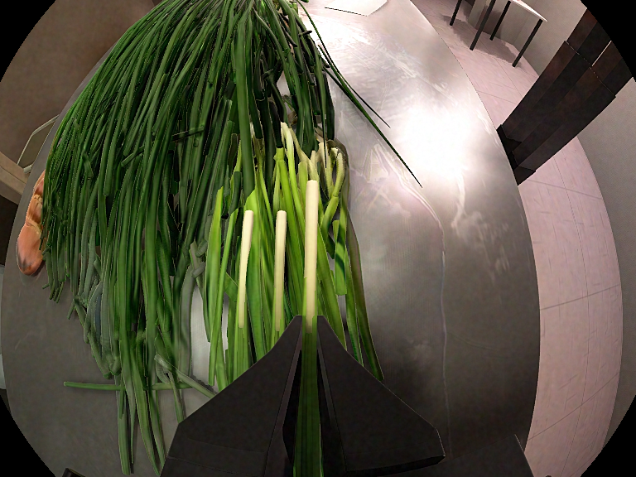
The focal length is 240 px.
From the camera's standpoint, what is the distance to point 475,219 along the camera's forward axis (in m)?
0.187

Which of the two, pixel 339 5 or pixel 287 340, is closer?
pixel 287 340

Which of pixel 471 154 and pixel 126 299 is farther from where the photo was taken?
pixel 471 154

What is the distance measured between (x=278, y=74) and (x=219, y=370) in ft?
0.961

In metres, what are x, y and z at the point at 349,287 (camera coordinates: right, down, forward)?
(0.022, 0.034, 0.167)

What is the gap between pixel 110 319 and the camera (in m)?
0.146

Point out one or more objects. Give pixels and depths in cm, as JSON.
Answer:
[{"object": "green onion", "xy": [239, 350], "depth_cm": 13.1}]

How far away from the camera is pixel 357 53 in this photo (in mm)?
257

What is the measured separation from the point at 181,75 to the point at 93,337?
0.803 feet

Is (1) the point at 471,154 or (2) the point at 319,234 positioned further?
(1) the point at 471,154

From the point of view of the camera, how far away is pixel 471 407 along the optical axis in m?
0.140

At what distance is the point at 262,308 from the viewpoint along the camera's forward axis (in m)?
0.151

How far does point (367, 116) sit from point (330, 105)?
40 millimetres

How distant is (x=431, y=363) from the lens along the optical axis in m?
0.154

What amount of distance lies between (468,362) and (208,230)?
0.231 metres

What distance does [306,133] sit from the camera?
19.7 centimetres

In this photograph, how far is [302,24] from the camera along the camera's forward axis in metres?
0.231

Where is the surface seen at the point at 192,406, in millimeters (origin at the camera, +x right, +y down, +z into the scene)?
(-99, 132, 143)
